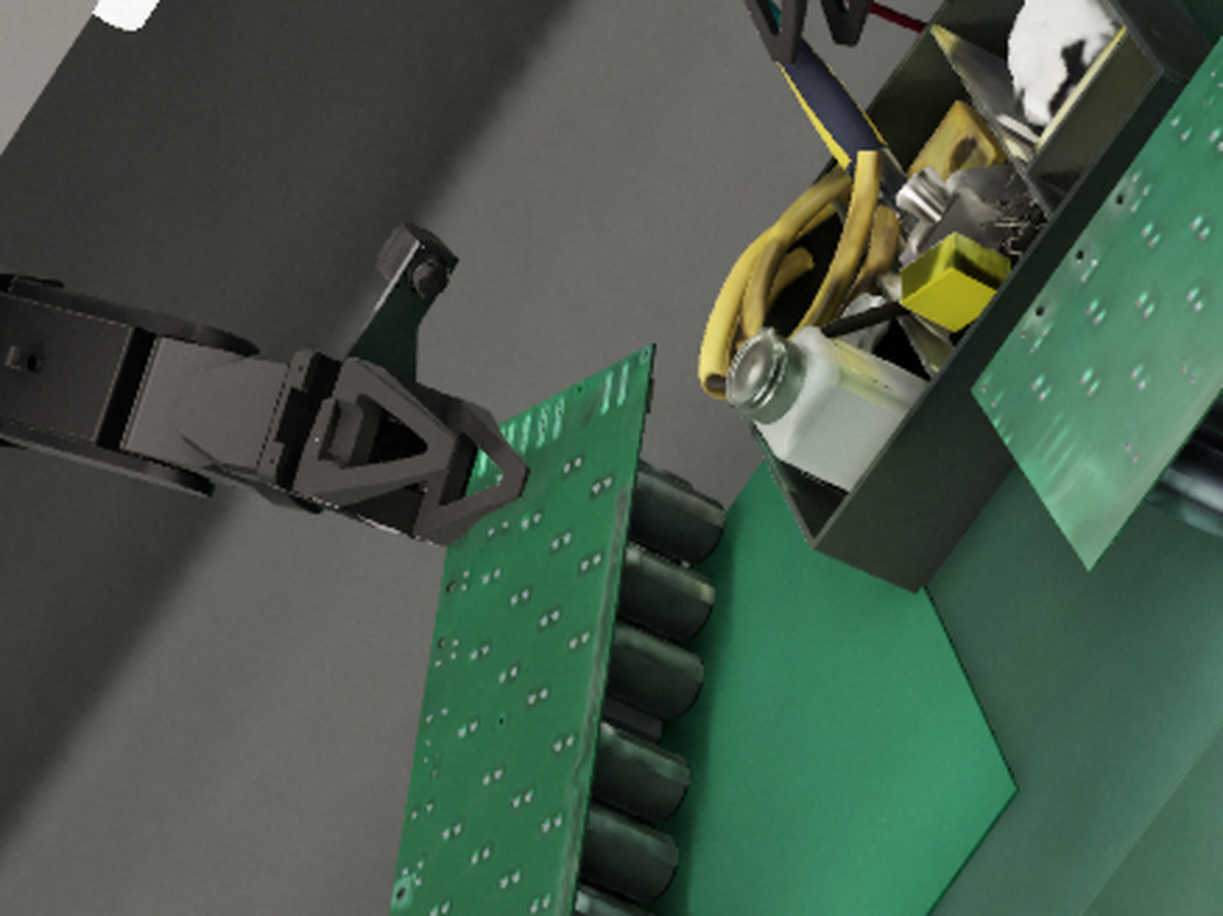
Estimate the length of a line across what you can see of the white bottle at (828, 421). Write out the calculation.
Actual size ≈ 6.7 cm
Edge pixels: (804, 471), (864, 351)
Size in pixels = √((864 - 804)² + (471 - 351)²) = 134 px
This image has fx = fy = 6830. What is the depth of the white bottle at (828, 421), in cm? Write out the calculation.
Distance from the camera = focal length × actual size / size in pixels = 6830 × 6.7 / 134 = 341.5 cm
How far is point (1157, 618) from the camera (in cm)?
311.8
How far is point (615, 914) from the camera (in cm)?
333.8
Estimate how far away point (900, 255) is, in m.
3.358
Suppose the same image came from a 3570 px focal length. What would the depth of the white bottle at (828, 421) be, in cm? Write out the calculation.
Distance from the camera = focal length × actual size / size in pixels = 3570 × 6.7 / 134 = 178.5 cm
